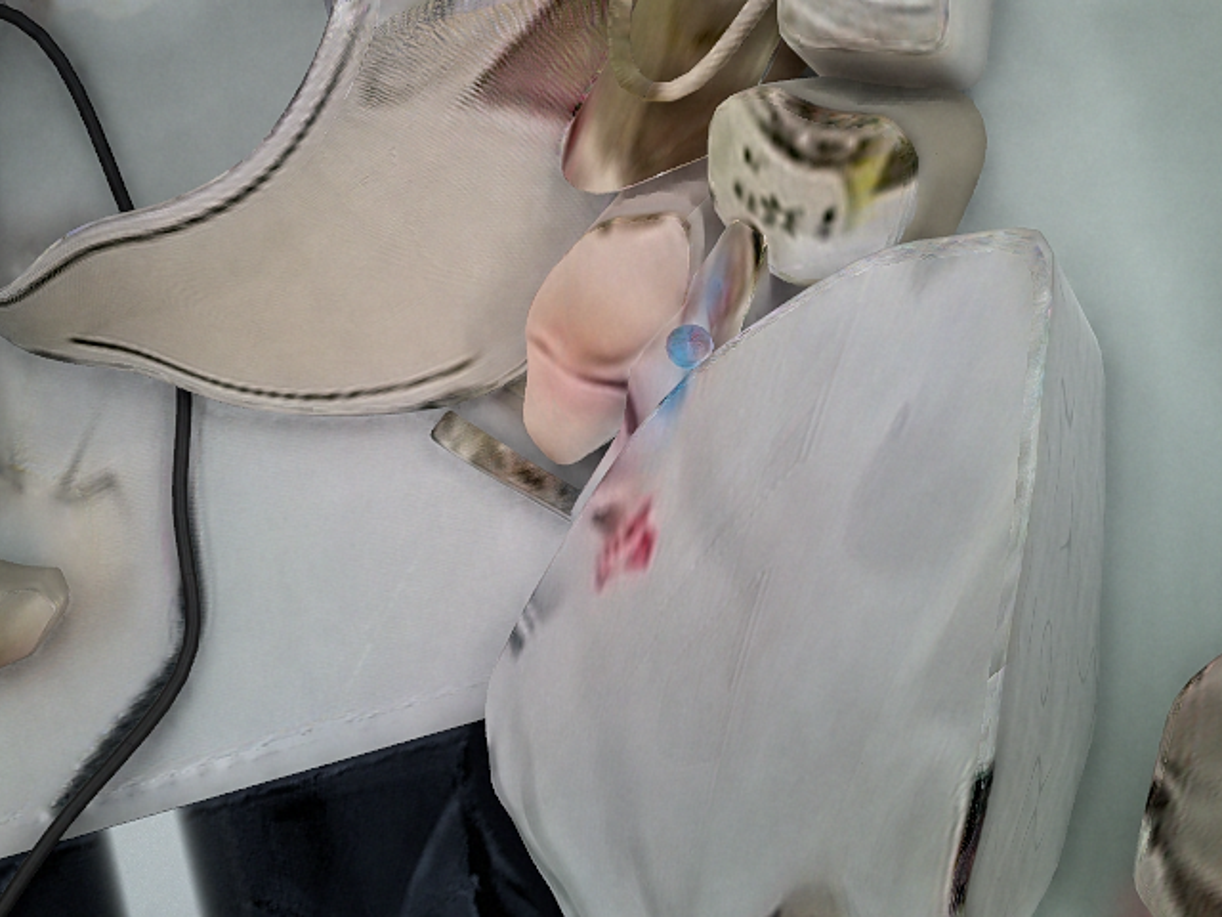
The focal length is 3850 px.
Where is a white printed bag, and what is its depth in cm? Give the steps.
Location: (879, 677)
Edge pixels: (544, 572), (1101, 572)
Span in pixels = 1101 - 544 = 557 px
True span ≈ 19.9 cm
Depth = focal length × true span / span in pixels = 3850 × 19.9 / 557 = 137.5 cm
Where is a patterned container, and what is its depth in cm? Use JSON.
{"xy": [812, 182], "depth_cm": 138.1}
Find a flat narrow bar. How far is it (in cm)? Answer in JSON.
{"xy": [463, 430], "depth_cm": 143.2}
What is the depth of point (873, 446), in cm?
134.0
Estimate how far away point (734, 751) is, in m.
1.304
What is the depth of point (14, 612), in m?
1.404
